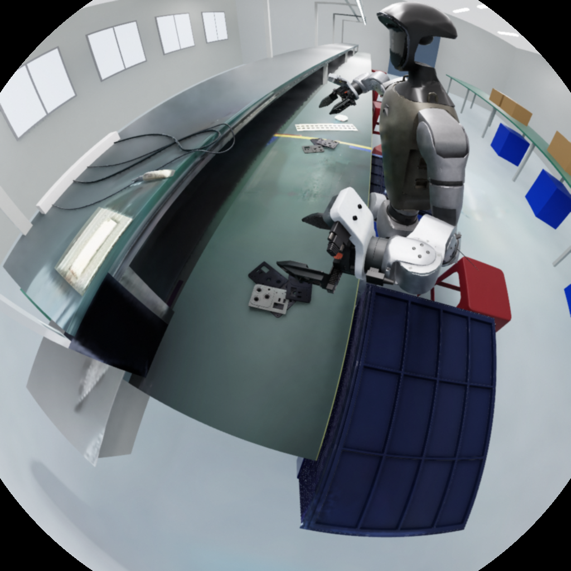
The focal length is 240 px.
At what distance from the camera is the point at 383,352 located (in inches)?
18.16

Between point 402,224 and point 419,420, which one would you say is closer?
point 419,420

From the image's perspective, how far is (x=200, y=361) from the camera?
414 millimetres

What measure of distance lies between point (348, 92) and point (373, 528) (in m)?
1.100

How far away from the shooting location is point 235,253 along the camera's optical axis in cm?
53.5

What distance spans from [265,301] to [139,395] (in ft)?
1.344

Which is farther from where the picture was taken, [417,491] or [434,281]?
[417,491]

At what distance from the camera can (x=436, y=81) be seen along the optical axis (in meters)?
0.257

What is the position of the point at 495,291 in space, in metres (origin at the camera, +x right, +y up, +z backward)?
(0.942, -0.026, -0.772)

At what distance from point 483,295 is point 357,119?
1.001 metres

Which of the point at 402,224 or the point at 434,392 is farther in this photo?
the point at 402,224

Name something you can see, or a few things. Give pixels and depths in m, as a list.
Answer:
- white dotted sheet [328, 127]: 0.867 m
- silver-grey metal plate [272, 298]: 0.463 m
- dark plate [296, 284]: 0.477 m

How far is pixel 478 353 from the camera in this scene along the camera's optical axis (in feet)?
1.424

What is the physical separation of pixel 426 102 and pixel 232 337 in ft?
1.855

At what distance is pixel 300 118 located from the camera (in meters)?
0.932

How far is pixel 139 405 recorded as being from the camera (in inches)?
18.76

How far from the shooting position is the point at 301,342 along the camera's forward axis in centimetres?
42.8

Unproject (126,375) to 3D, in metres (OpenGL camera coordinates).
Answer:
(-0.335, -0.190, -0.397)
